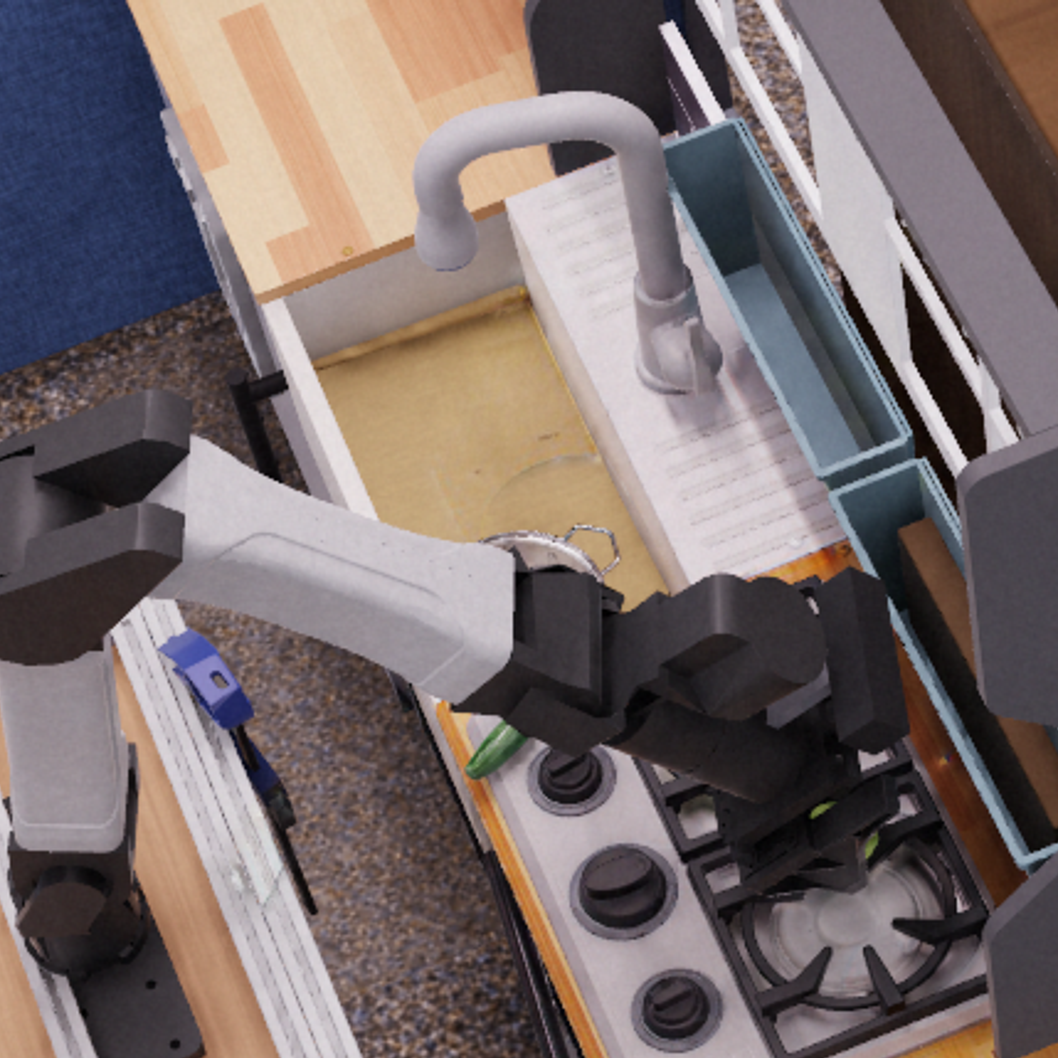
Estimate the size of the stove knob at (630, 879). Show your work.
Real size ≈ 4.6 cm
Endpoints: (592, 918), (652, 858)
Size in the image = √((652 − 592)² + (918 − 858)²) = 85 px
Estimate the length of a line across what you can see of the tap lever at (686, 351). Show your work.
Real size ≈ 4.2 cm
Endpoints: (675, 328), (708, 394)
Size in the image = √((708 − 675)² + (394 − 328)²) = 74 px
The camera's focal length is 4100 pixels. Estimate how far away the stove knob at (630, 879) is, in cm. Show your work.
Distance from the camera = focal length × real size ÷ size in the image = 4100 × 4.6 ÷ 85 = 221.9 cm
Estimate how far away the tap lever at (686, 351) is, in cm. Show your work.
Distance from the camera = focal length × real size ÷ size in the image = 4100 × 4.2 ÷ 74 = 232.7 cm
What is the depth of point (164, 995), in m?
2.214
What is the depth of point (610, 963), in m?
2.185
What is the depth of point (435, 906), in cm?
284.8
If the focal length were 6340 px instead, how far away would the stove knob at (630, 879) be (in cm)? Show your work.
Distance from the camera = focal length × real size ÷ size in the image = 6340 × 4.6 ÷ 85 = 343.1 cm
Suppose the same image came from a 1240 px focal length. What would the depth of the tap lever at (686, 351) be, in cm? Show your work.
Distance from the camera = focal length × real size ÷ size in the image = 1240 × 4.2 ÷ 74 = 70.4 cm
